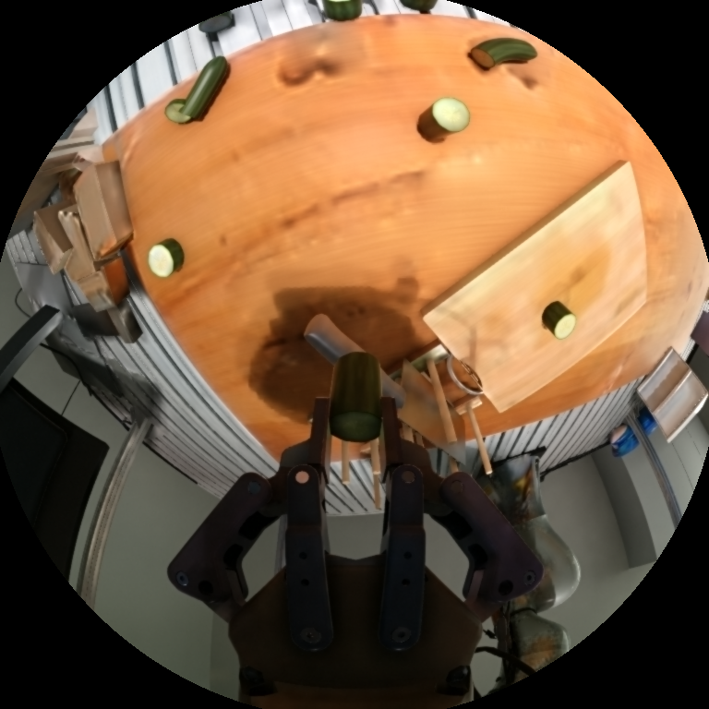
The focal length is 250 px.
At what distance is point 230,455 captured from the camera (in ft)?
1.550

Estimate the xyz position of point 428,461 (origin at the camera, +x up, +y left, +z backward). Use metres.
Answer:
(-0.044, -0.030, -0.094)

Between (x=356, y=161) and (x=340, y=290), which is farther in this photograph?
(x=340, y=290)

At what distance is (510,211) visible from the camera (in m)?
0.176

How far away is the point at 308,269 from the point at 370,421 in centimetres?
16.2

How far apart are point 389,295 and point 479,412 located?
256 millimetres

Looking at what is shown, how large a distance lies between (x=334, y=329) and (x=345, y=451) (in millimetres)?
160

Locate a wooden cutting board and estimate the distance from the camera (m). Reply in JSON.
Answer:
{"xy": [527, 272], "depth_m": 0.198}

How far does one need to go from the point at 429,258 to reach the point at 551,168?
0.164m

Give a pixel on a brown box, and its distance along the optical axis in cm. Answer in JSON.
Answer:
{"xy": [108, 210], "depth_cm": 13.0}

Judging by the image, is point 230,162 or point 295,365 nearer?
point 230,162

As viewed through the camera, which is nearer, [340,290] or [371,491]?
[340,290]

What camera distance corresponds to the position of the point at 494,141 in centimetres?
13.6

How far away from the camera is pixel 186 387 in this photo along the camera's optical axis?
332 mm

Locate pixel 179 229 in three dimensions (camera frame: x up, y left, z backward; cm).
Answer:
(12.2, 17.0, -18.3)

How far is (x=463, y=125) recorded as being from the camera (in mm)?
106

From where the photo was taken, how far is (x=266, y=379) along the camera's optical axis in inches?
12.28

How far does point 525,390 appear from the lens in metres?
0.309

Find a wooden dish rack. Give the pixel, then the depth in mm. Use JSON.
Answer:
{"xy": [424, 357], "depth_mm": 272}

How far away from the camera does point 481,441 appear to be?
0.286m
